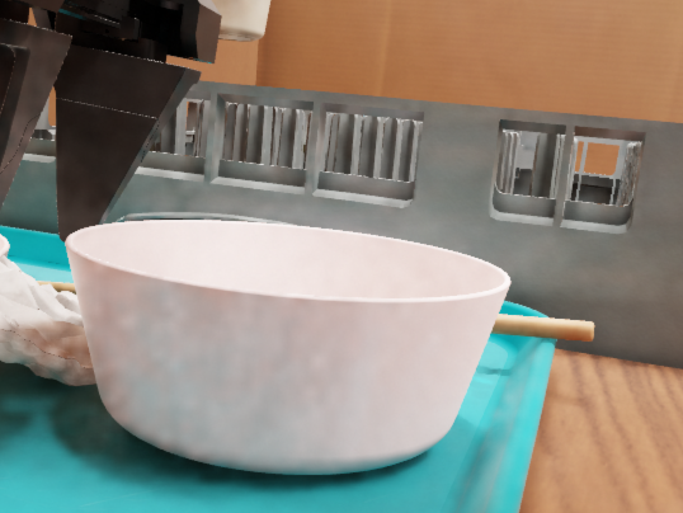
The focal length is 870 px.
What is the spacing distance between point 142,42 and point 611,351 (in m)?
0.233

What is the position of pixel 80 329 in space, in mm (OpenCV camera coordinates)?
(-85, 24, 279)

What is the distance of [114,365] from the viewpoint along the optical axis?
20.5 centimetres

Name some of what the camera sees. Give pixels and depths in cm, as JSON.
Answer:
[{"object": "pink bowl", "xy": [344, 321], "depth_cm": 18.4}, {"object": "wooden chopstick", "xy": [575, 333], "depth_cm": 30.9}]

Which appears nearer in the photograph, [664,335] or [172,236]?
[172,236]

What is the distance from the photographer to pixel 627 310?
14.91 inches

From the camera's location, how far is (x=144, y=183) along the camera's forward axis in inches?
17.31

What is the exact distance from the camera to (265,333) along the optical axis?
0.183 metres

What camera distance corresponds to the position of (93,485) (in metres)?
0.191

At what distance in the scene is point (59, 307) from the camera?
0.292m

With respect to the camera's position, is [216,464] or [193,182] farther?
[193,182]

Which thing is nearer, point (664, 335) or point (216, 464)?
point (216, 464)

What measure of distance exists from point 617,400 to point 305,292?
12.4 centimetres

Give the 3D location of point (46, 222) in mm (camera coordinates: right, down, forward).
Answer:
(-155, -17, 457)

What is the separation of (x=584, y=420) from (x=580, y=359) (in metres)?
0.088

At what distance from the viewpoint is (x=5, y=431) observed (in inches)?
8.56

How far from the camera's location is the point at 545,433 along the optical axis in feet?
0.896

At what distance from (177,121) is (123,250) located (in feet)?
0.810
